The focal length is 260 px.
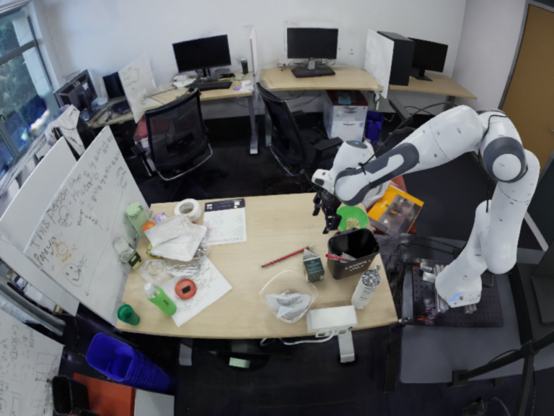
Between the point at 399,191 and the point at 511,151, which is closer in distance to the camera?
the point at 511,151

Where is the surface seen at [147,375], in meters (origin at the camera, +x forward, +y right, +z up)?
(1.105, -0.701, -0.904)

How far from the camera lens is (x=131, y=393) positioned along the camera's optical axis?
0.849 m

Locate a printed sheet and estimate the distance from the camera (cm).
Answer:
(233,224), 125.7 cm

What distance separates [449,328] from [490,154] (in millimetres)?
738

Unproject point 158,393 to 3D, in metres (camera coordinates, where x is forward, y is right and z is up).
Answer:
(1.073, -0.641, -1.003)

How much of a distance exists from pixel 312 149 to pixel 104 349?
2121 millimetres

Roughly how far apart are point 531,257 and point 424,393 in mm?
1038

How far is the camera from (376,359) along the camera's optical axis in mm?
1403

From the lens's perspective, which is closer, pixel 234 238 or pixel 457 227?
pixel 234 238

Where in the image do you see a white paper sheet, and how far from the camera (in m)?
(212, 277), 1.064 m

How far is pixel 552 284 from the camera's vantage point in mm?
705

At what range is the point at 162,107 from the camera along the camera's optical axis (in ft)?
5.312

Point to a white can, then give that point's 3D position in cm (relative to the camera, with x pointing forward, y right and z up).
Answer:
[368,289], at (80.2, 30.2, -26.7)

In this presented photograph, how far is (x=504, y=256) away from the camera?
1.698 ft

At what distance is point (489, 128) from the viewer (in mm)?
428

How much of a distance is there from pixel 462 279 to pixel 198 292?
101.3 centimetres

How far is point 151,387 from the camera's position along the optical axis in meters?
1.123

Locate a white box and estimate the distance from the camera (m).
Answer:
(338, 318), 0.863 m

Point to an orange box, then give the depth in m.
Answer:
[388, 208], 1.463 m

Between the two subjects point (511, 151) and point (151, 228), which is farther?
point (151, 228)

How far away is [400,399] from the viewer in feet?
3.924
